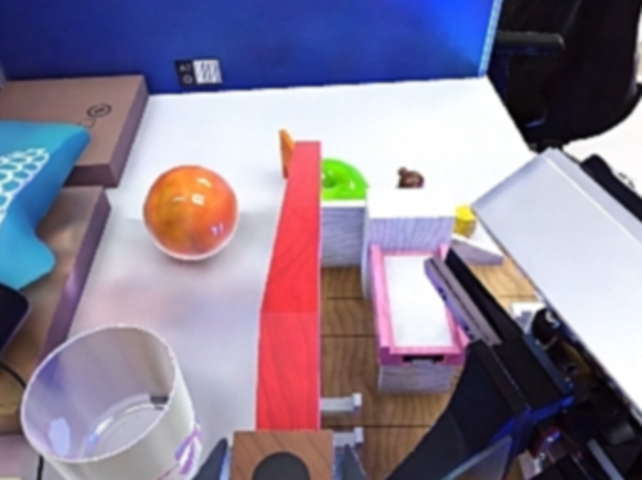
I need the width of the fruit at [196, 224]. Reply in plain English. The real-world width of the fruit at [196, 224] is close to 7.5 cm.
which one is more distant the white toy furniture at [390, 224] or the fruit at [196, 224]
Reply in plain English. Ranking the white toy furniture at [390, 224] and the fruit at [196, 224] by depth, the farther comes out as the fruit.
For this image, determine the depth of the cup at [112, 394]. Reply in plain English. The camera is separated from the cup at [112, 394] by 33.8 cm.
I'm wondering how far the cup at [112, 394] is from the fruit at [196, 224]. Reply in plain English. The real-world distance between the fruit at [196, 224] and the cup at [112, 394] is approximately 13.5 cm.
